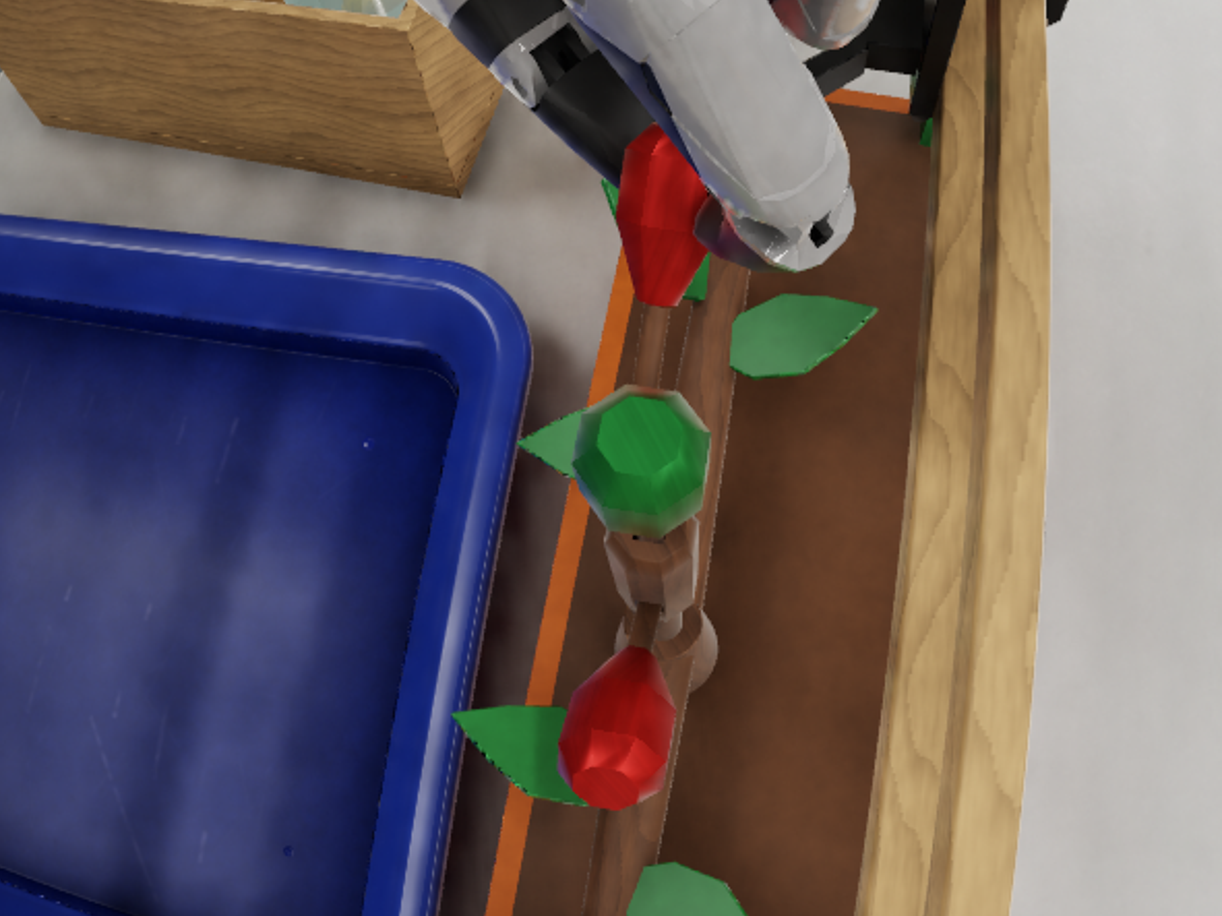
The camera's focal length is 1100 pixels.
> Distance from camera: which is greater, the red teardrop-shaped bulb at (631, 745) or the blue container?
The blue container is more distant.
> How wide do my fingers need to spread to hold the green fruit at (642, 449)? I need it in centimetres.
My estimate is 1.5 cm.
> What's the distance to the green fruit at (642, 449) from the camera position? I need it in centimetres.
Depth: 11.9 cm.
